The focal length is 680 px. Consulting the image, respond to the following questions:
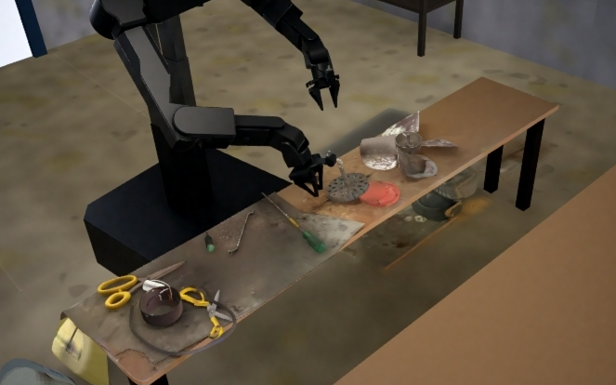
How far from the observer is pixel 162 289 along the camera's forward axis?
1.765m

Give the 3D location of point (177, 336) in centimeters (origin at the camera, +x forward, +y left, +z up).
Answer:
(167.6, 32.0, -35.3)

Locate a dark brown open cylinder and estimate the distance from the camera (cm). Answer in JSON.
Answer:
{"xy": [149, 307], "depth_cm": 176.0}

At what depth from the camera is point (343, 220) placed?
200.5 cm

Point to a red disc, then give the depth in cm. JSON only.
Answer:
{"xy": [380, 194], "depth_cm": 209.5}

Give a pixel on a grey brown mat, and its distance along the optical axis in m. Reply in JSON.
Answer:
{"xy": [262, 244], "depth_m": 1.941}

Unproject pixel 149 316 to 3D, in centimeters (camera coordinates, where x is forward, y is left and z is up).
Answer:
(168.2, 39.3, -30.7)

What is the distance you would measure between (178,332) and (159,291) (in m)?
0.138

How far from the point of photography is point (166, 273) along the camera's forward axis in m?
1.856

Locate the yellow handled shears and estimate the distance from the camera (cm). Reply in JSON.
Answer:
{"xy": [125, 294], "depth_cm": 178.2}

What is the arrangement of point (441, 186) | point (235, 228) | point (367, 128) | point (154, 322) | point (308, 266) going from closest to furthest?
point (154, 322) → point (308, 266) → point (235, 228) → point (441, 186) → point (367, 128)

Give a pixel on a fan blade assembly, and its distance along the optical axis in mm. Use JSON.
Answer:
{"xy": [373, 150], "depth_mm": 2261}

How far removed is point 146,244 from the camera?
2300mm

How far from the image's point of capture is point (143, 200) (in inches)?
98.52

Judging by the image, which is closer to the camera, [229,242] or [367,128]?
[229,242]

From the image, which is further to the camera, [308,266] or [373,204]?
[373,204]

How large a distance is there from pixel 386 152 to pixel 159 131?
0.752m

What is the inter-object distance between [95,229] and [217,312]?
0.878 metres

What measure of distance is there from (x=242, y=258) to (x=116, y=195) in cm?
84.9

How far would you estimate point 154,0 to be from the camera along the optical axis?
1.842 metres

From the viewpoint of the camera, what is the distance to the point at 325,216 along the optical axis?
202.8 cm

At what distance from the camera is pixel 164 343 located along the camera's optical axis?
5.443ft

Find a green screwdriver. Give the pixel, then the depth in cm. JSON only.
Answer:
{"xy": [319, 247], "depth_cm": 187.8}
